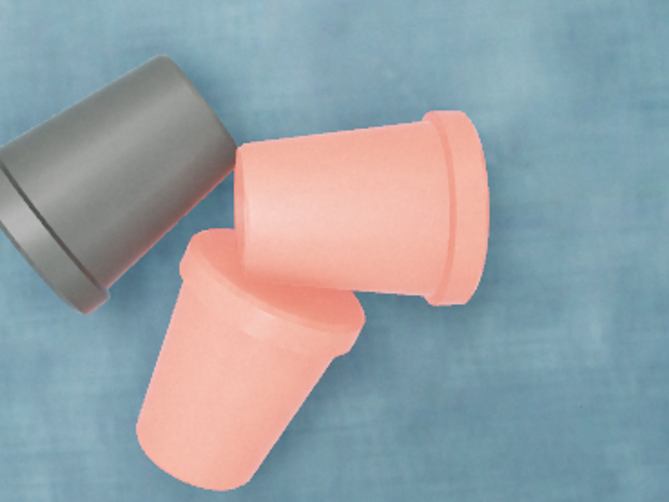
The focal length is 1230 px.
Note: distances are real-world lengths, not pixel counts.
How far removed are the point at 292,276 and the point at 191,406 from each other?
0.025 meters

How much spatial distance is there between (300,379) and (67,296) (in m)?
0.036

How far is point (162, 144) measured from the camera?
17.6cm

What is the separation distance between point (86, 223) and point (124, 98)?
0.75 inches

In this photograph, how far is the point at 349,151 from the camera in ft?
0.577

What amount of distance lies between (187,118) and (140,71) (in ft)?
0.036

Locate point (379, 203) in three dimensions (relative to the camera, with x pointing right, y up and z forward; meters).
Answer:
(0.006, 0.007, 0.173)

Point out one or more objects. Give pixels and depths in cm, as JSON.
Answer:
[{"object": "dark grey tapered container", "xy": [142, 140], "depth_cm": 17.6}]

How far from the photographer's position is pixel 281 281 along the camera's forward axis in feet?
0.589

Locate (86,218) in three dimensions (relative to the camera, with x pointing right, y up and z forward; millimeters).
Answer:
(-35, 5, 174)

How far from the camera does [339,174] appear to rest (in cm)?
17.4

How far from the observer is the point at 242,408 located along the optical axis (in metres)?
0.181

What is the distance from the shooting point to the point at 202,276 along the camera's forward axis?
0.177 m

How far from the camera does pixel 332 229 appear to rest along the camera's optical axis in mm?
173

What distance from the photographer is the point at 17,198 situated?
0.561ft
